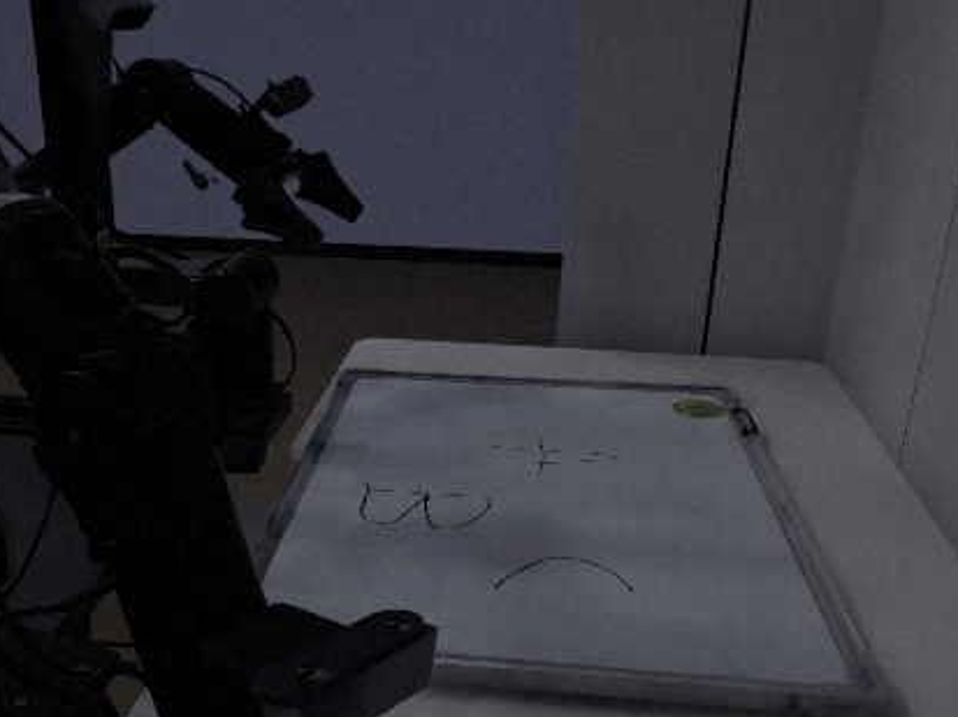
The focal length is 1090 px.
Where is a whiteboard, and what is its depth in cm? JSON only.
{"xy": [666, 597], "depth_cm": 80.3}
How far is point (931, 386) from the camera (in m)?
0.987
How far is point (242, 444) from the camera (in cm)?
113.5
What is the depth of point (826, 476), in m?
1.038
